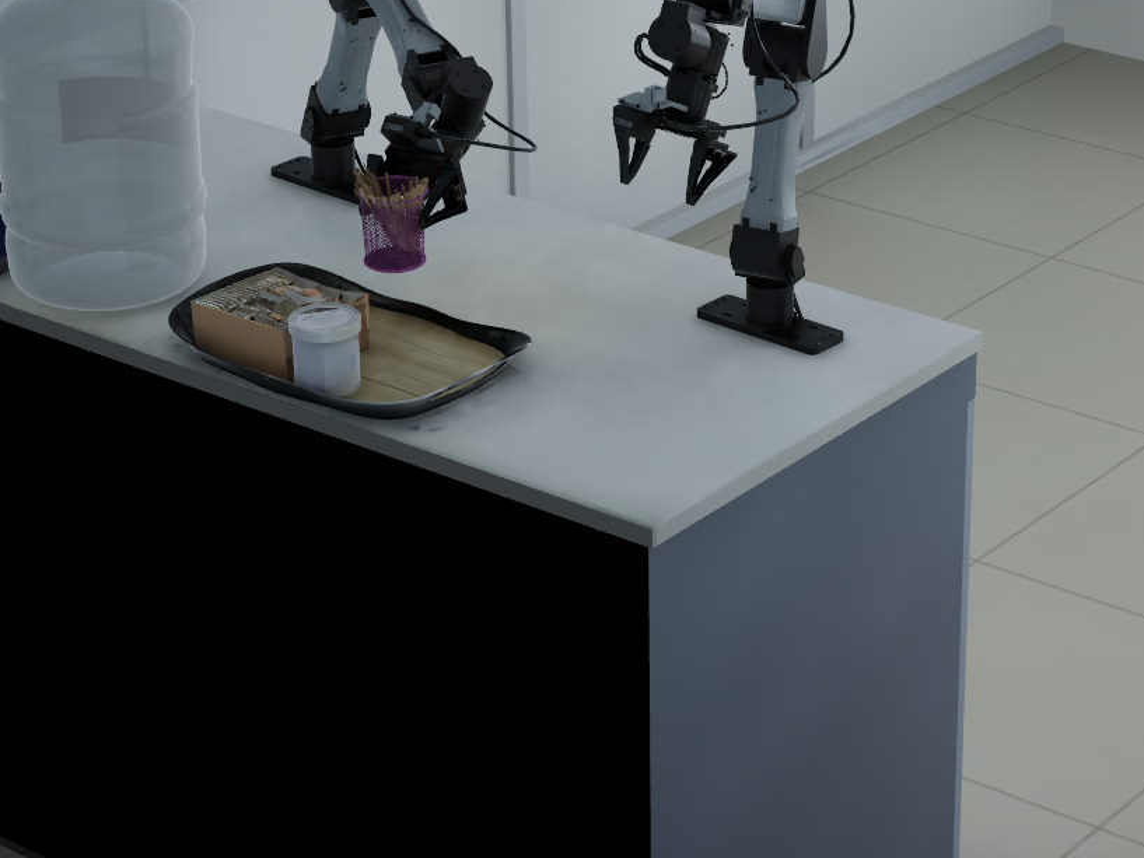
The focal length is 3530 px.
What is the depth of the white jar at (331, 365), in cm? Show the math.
Real size ~ 8.1 cm
Edge pixels: (294, 368), (359, 364)
Size in pixels = sqrt((359 - 294)**2 + (368 - 364)**2) = 65 px
Distance = focal length * real size / size in pixels = 3530 * 8.1 / 65 = 439.9 cm
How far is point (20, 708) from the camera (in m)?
4.96
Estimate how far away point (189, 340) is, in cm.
451.7
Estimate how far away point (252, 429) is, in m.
4.46
